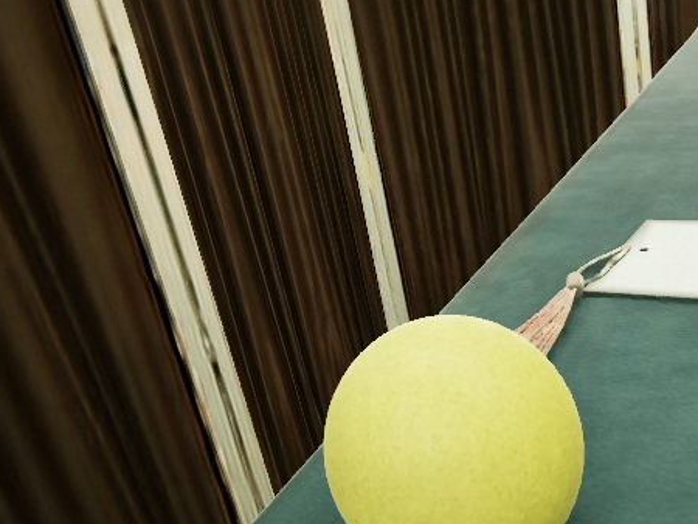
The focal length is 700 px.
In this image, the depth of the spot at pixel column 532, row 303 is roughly 25.3 cm.
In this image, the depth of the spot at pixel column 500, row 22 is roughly 121.7 cm.
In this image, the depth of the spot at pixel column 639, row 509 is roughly 15.2 cm.
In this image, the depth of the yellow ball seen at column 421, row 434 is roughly 12.2 cm.
